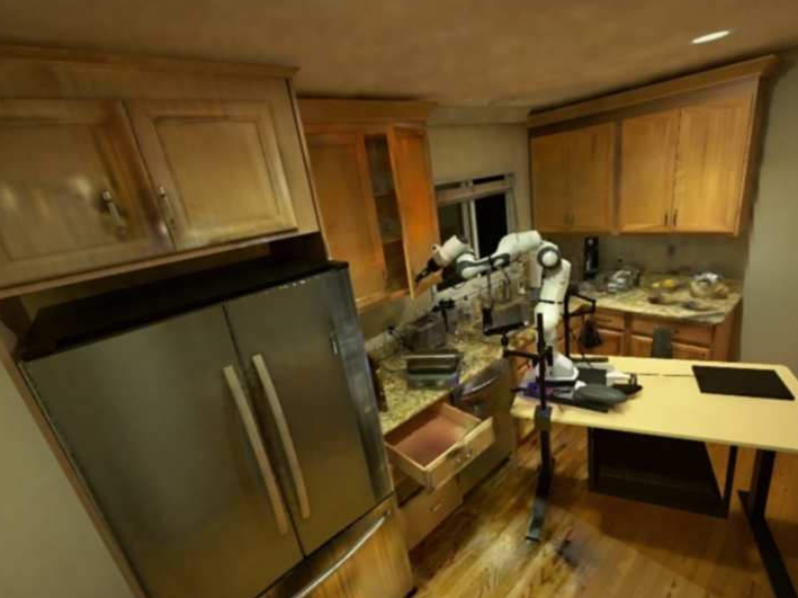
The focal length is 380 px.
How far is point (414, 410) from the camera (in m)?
1.943
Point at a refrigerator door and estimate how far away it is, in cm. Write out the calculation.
Position in the image: (314, 449)
Endpoints: (262, 429), (374, 392)
Size in pixels = √((374 − 262)² + (429 − 392)²) = 118 px
Real size ≈ 44.9 cm
Depth = focal length × real size ÷ size in pixels = 380 × 44.9 ÷ 118 = 144.6 cm
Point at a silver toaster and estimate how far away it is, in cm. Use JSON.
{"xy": [429, 330], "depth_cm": 250.5}
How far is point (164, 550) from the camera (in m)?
1.130
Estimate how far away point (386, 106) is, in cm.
189.3
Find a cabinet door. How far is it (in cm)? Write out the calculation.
Position in the image: (415, 206)
Endpoints: (405, 127), (428, 289)
Size in pixels = √((428 − 405)² + (289 − 127)²) = 164 px
Real size ≈ 85.4 cm
Depth = focal length × real size ÷ size in pixels = 380 × 85.4 ÷ 164 = 197.9 cm
